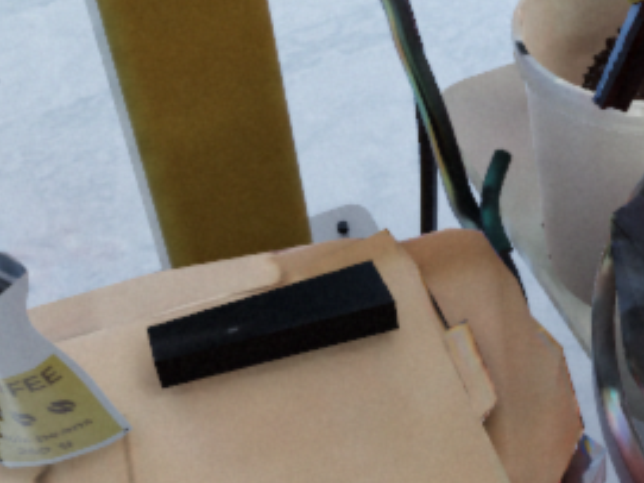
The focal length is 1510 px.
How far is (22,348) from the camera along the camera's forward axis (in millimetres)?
1030

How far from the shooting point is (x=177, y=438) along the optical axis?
1143 millimetres

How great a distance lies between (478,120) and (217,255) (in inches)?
12.35

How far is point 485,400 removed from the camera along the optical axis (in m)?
1.141

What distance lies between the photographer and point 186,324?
1.171 m

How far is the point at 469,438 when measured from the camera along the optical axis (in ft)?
3.689

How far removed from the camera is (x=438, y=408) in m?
1.146

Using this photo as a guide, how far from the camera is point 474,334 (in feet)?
3.951

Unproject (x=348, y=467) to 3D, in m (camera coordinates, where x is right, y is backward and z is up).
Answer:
(0.019, -1.116, -0.164)

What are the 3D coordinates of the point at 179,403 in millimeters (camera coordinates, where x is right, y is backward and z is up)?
(-110, -1166, -124)

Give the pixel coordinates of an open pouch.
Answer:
[43, 403]

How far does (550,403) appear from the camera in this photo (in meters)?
1.152
